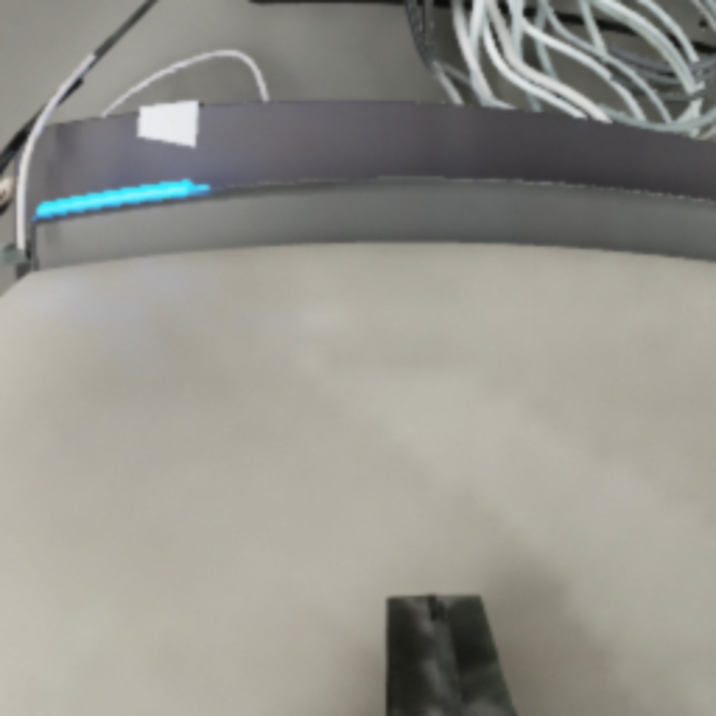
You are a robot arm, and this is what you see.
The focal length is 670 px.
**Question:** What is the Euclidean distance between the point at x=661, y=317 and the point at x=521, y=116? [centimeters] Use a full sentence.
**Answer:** Going straight from the point at x=661, y=317 to the point at x=521, y=116 covers 13.1 cm.

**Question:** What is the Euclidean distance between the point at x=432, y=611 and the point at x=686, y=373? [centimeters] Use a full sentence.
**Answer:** Going straight from the point at x=432, y=611 to the point at x=686, y=373 covers 12.3 cm.

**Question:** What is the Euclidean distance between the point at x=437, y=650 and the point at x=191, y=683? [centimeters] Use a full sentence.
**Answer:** Going straight from the point at x=437, y=650 to the point at x=191, y=683 covers 4.5 cm.

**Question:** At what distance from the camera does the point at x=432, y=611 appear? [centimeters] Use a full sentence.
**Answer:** From where the picture was taken, the point at x=432, y=611 is about 7.2 cm away.

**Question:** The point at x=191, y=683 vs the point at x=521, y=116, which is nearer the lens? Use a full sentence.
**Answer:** Out of the point at x=191, y=683 and the point at x=521, y=116, closest to the camera is the point at x=191, y=683.

